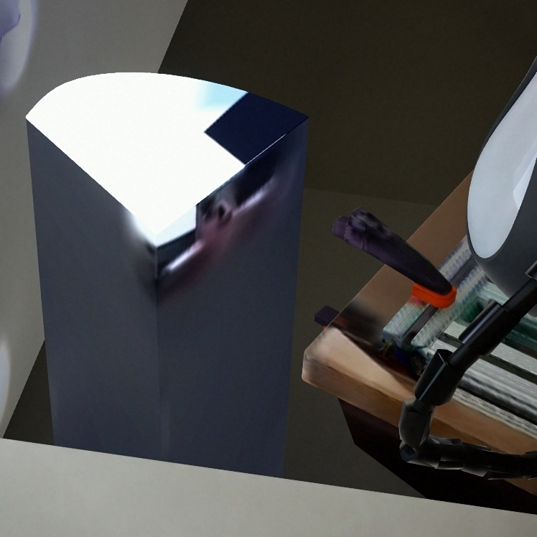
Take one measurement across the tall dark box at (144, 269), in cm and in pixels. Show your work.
Actual span ≈ 27.1 cm
Edge pixels: (38, 262), (296, 281)
Apparent span = √((296 - 38)² + (281 - 262)²) = 259 px
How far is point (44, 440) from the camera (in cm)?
193.5
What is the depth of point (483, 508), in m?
0.93
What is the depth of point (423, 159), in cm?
240.0
